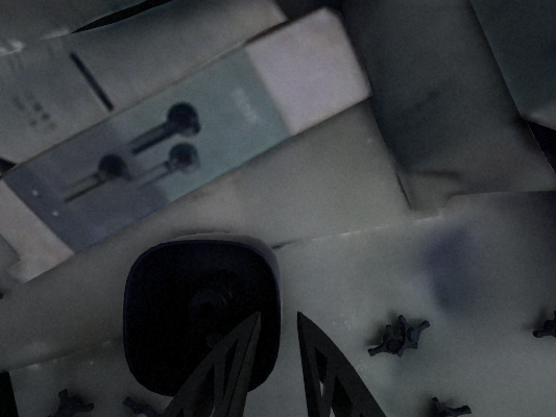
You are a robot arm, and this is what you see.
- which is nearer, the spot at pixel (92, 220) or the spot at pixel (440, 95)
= spot at pixel (440, 95)
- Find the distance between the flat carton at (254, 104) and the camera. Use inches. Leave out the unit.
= 5.8
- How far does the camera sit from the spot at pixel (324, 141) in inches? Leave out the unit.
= 6.5
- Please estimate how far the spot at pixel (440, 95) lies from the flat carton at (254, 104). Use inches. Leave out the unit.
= 4.8
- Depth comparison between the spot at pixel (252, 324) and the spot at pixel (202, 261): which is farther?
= spot at pixel (202, 261)
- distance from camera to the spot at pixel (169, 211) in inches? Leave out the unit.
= 6.6
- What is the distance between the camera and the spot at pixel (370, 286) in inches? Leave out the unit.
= 6.4
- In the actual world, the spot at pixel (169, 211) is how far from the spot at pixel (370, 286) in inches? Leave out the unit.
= 7.0
